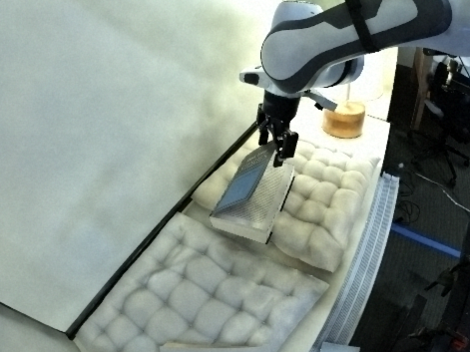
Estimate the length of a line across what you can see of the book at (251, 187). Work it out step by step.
Actual size ≈ 14.6 cm
Edge pixels: (231, 179), (285, 202)
Apparent size = √((285 − 231)² + (202 − 179)²) = 59 px
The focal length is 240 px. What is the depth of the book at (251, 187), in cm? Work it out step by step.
Distance from the camera = focal length × actual size ÷ apparent size = 240 × 14.6 ÷ 59 = 59.4 cm
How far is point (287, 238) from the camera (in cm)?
52.0
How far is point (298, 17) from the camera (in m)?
0.307
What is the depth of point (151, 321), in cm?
43.8
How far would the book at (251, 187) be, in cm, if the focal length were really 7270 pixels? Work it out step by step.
Distance from the camera = focal length × actual size ÷ apparent size = 7270 × 14.6 ÷ 59 = 1799.0 cm
